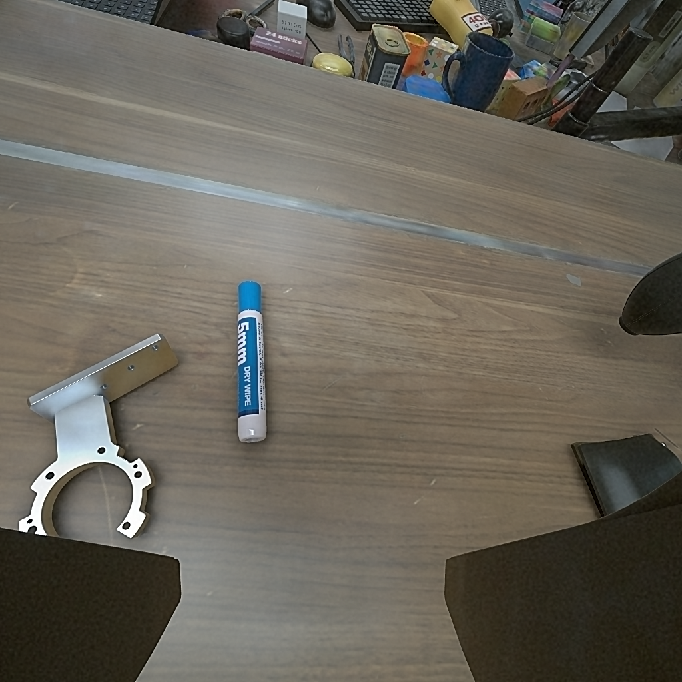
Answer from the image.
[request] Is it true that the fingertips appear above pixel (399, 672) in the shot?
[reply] Yes.
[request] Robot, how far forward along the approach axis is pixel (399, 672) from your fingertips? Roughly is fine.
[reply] 0.08 m.
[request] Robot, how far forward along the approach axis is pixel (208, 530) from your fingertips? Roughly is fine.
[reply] 0.10 m.
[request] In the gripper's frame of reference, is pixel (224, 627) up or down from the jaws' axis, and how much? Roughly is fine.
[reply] Down by 0.10 m.
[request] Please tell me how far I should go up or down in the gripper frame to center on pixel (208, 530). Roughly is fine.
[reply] Down by 0.06 m.
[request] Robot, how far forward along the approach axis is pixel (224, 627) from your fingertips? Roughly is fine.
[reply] 0.08 m.
